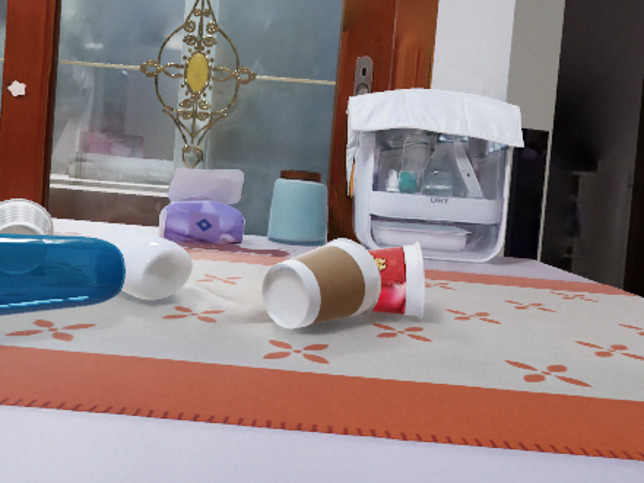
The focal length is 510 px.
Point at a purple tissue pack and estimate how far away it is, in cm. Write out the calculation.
Location: (192, 187)
Endpoints: (201, 243), (203, 169)
Apparent span = √((203 - 201)² + (243 - 169)²) = 74 px
Physical span ≈ 12.8 cm
Depth = focal length · physical span / apparent span = 510 · 12.8 / 74 = 88.2 cm
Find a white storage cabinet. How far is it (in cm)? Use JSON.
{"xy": [400, 139], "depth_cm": 105.0}
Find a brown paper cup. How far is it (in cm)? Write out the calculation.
Location: (330, 286)
Endpoints: (261, 293), (379, 272)
Apparent span = √((379 - 261)² + (293 - 272)²) = 120 px
Physical span ≈ 10.6 cm
Depth = focal length · physical span / apparent span = 510 · 10.6 / 120 = 45.0 cm
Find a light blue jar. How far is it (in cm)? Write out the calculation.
Location: (294, 221)
Endpoints: (296, 244), (303, 170)
Apparent span = √((303 - 296)² + (244 - 170)²) = 74 px
Physical span ≈ 14.0 cm
Depth = focal length · physical span / apparent span = 510 · 14.0 / 74 = 96.5 cm
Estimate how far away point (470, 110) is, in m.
0.908
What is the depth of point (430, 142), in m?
1.050
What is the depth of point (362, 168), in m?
0.918
